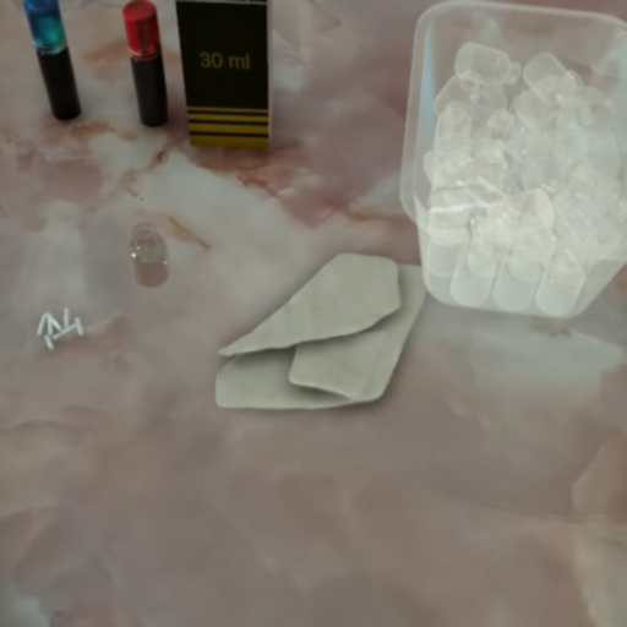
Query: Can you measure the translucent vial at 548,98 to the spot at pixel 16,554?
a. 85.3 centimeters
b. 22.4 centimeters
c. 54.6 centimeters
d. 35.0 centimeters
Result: d
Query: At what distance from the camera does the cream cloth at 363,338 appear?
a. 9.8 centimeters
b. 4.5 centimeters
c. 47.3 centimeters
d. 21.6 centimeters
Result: c
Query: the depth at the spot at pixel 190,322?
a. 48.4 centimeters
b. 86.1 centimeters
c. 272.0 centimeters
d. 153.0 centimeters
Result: a
